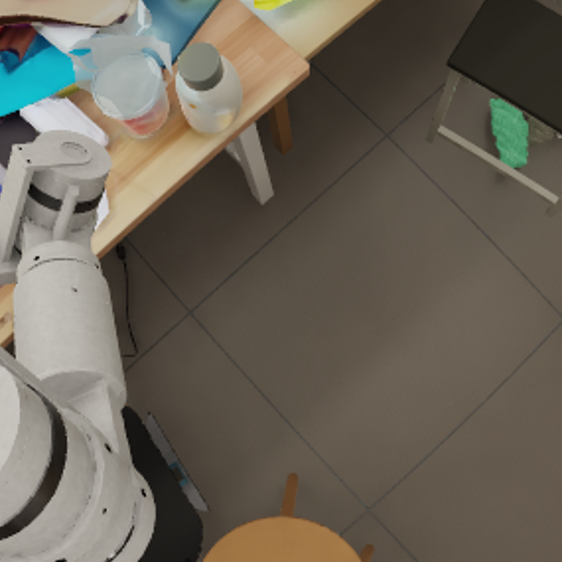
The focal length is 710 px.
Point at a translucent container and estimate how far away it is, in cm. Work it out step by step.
Pixel: (137, 87)
Edges: (119, 35), (119, 122)
Apparent size = 122 - 35 = 87 px
True size ≈ 11.7 cm
Distance from the camera = focal length * true size / apparent size = 710 * 11.7 / 87 = 95.5 cm
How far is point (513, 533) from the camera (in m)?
1.543
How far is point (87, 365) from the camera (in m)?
0.551
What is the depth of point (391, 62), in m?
1.803
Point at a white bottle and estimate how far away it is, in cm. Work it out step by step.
Pixel: (198, 73)
Edges: (178, 96), (238, 78)
Apparent size = sqrt((238 - 178)^2 + (96 - 78)^2) = 63 px
True size ≈ 8.5 cm
Distance from the camera = focal length * true size / apparent size = 710 * 8.5 / 63 = 95.8 cm
